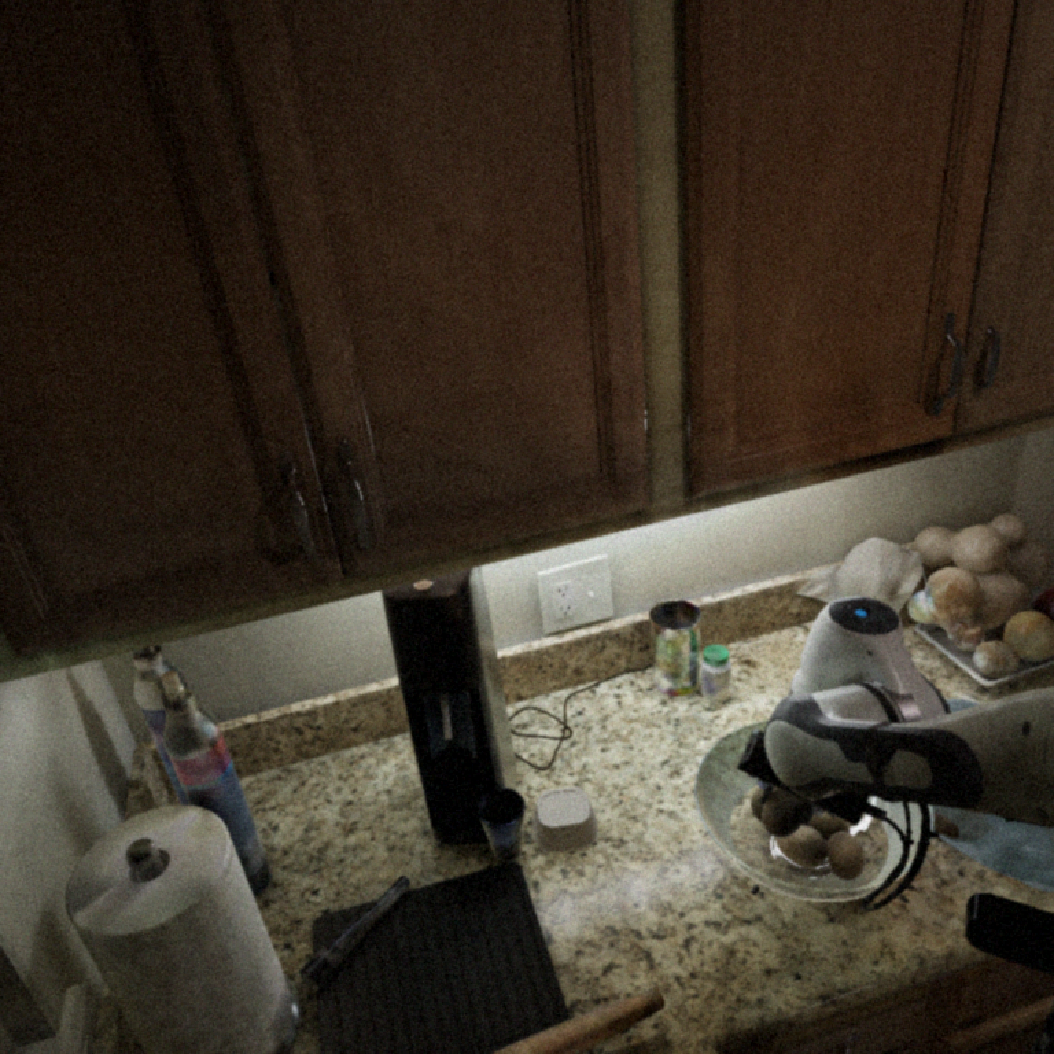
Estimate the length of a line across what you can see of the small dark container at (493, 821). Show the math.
Real span ~ 5.5 cm
Opposite edges: (482, 824), (522, 824)
Span in pixels = 522 - 482 = 40 px
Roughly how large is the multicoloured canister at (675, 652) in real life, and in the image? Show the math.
Real span ~ 15.8 cm
Opposite edges: (675, 600), (675, 695)
Span in pixels = 695 - 600 = 95 px
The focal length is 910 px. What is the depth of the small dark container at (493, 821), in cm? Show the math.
Depth = focal length * real span / span in pixels = 910 * 5.5 / 40 = 125.1 cm
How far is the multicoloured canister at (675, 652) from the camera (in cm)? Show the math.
Depth = focal length * real span / span in pixels = 910 * 15.8 / 95 = 151.3 cm
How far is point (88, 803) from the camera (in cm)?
112.8
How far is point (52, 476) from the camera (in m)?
0.854
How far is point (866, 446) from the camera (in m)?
1.096
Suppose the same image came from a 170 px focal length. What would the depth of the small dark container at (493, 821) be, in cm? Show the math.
Depth = focal length * real span / span in pixels = 170 * 5.5 / 40 = 23.4 cm
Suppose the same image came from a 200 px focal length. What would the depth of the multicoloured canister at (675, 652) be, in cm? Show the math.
Depth = focal length * real span / span in pixels = 200 * 15.8 / 95 = 33.3 cm
